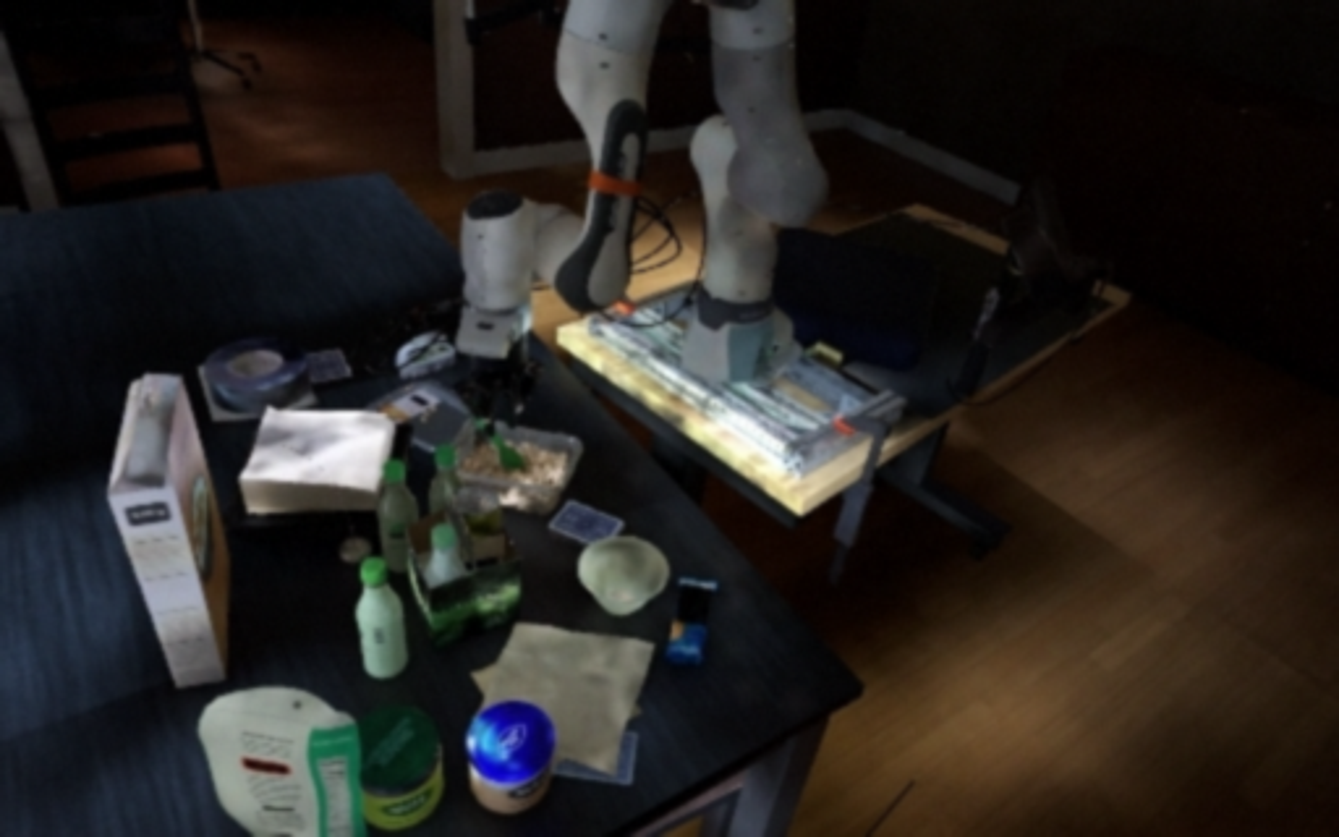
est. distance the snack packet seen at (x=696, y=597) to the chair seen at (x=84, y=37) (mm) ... 2168
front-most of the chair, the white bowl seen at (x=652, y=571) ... white bowl
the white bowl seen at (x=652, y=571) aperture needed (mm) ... 104
